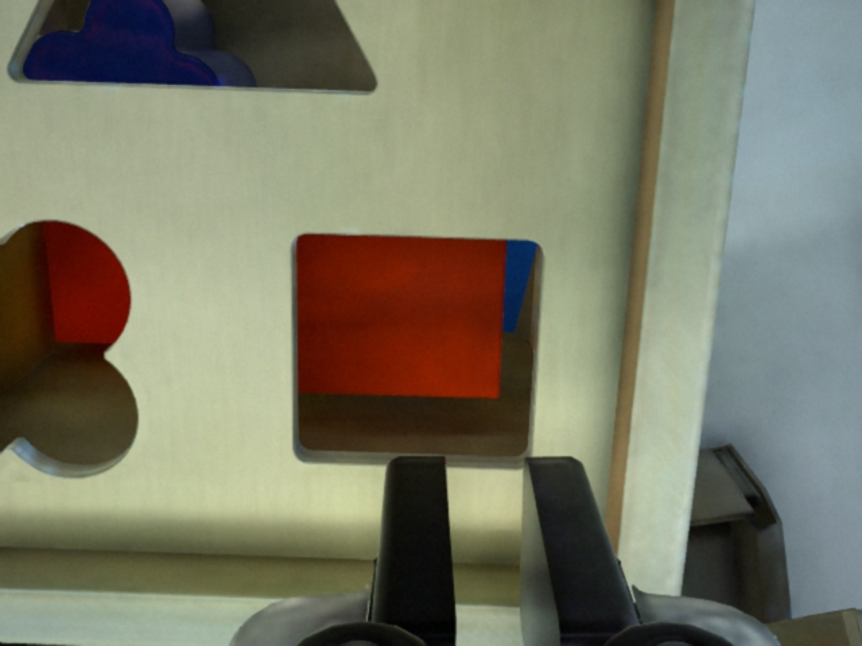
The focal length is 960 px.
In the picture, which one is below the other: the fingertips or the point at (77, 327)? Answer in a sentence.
The fingertips appear below the point at (77, 327) in the picture.

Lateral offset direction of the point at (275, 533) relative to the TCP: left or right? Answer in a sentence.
In the photo, the point at (275, 533) is found to the left of the gripper.

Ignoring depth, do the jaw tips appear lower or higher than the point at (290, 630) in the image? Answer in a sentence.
The jaw tips are higher in the image.

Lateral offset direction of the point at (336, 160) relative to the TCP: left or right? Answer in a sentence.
In the photo, the point at (336, 160) is found to the left of the gripper.

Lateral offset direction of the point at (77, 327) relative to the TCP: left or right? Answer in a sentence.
In the photo, the point at (77, 327) is found to the left of the gripper.

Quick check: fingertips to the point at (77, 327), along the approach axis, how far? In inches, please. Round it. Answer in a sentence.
Along where the gripper points, the separation between its tips and the point at (77, 327) is 5 inches.

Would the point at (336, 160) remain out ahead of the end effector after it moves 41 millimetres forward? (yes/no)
No.

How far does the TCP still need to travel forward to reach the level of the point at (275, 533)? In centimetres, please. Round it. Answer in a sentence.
The forward offset of the point at (275, 533) from the gripper's fingertips along the gripper's axis is 3 centimetres.

